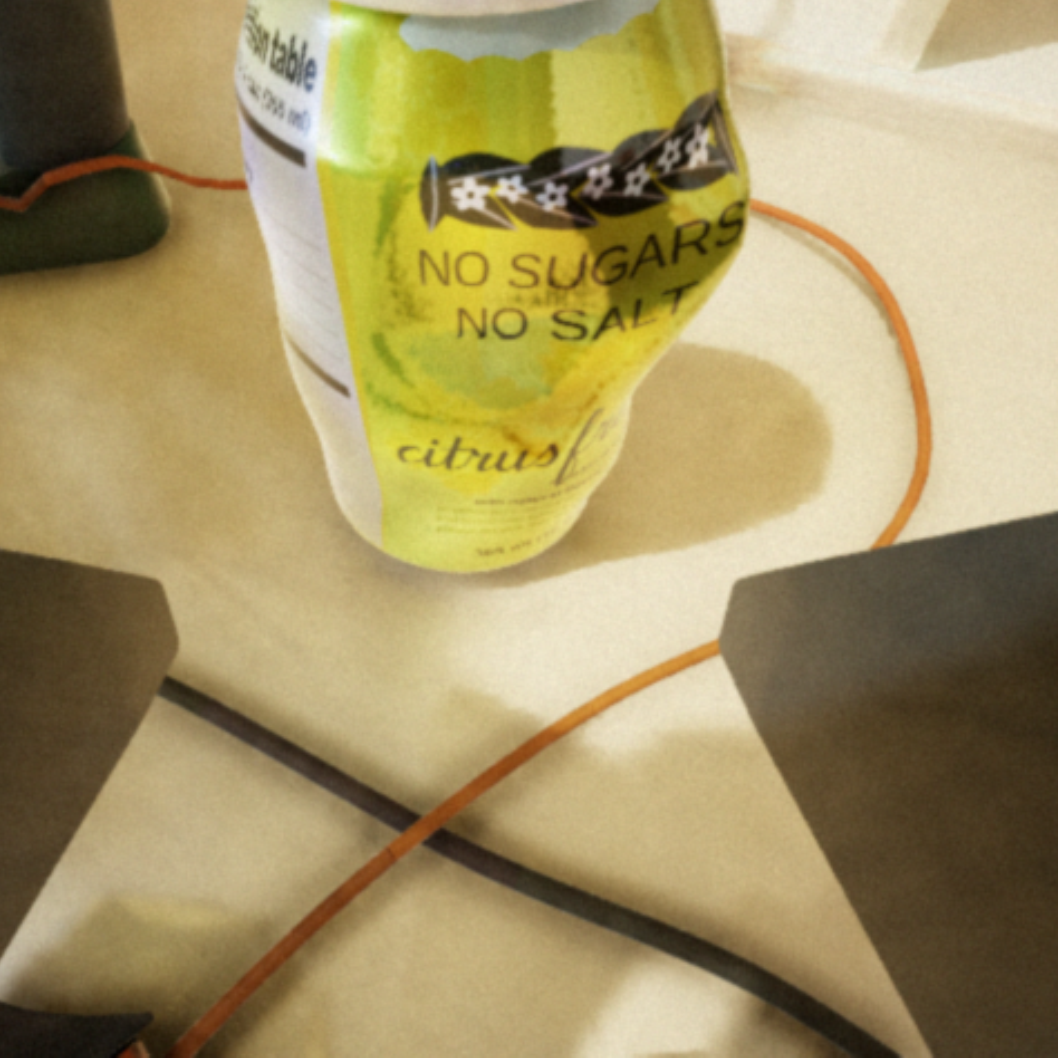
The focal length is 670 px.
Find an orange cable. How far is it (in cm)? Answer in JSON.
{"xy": [505, 764], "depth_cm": 13.3}
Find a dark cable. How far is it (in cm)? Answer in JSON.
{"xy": [822, 1018], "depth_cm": 11.2}
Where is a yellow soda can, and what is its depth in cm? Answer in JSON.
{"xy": [545, 264], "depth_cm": 8.8}
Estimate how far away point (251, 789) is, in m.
0.139
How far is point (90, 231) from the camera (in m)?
0.215
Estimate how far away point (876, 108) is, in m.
0.272
